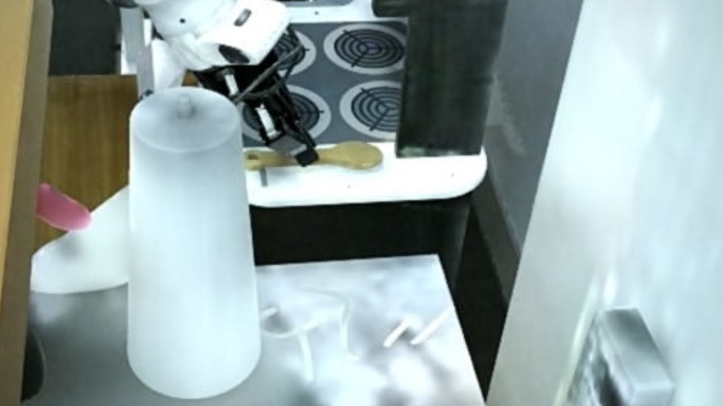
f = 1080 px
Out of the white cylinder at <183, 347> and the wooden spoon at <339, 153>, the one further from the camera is the wooden spoon.
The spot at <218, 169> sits fifty-nine centimetres from the camera.
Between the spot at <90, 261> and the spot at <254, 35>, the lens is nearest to the spot at <90, 261>.
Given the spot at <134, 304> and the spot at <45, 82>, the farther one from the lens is the spot at <134, 304>.
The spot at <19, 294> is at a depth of forty centimetres.
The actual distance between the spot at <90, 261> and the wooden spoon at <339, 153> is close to fifty centimetres.
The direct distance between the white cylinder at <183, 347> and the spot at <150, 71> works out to forty-nine centimetres.
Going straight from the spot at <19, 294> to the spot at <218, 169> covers twenty centimetres.
